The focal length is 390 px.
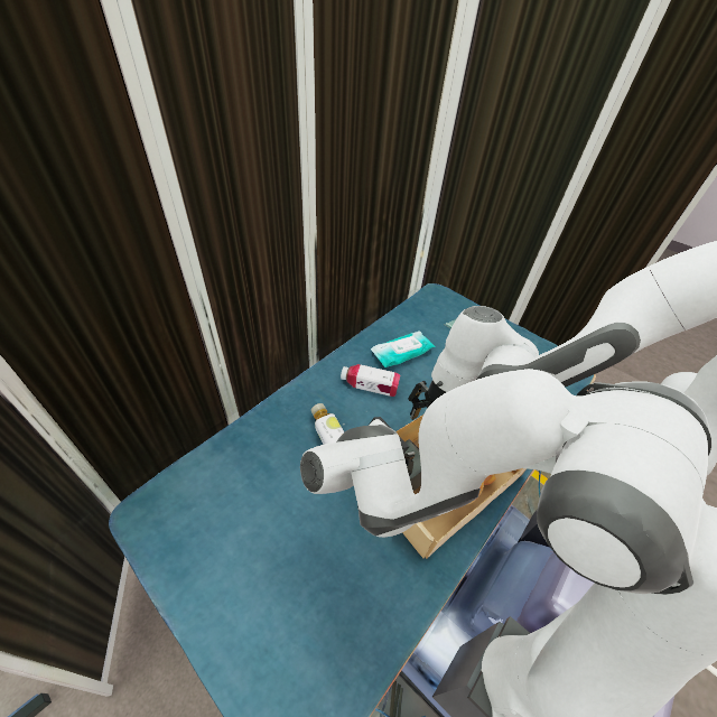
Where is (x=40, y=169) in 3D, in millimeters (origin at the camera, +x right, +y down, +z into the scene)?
(-614, -365, 763)

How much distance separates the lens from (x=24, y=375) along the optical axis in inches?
37.64

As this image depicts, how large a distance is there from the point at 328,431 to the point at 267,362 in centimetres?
68.1

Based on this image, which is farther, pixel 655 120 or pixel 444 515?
pixel 655 120

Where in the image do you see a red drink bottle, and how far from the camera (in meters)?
(363, 372), 1.216 meters

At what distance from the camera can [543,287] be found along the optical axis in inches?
79.75

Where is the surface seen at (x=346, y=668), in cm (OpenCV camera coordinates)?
(-2.3, 60.1, 76.6)

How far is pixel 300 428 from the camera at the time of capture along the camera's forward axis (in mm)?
1133

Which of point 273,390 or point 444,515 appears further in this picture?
point 273,390

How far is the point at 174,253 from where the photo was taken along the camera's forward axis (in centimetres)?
104.7

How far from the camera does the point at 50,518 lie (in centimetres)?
106.1

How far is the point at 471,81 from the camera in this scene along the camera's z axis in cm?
132.2

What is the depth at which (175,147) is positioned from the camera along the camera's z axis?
35.95 inches

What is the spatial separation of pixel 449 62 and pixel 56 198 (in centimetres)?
119.2

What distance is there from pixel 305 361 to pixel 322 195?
0.799m

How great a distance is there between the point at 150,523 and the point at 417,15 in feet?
5.071

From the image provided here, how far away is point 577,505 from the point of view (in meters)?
0.309

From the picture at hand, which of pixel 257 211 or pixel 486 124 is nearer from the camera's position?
pixel 257 211
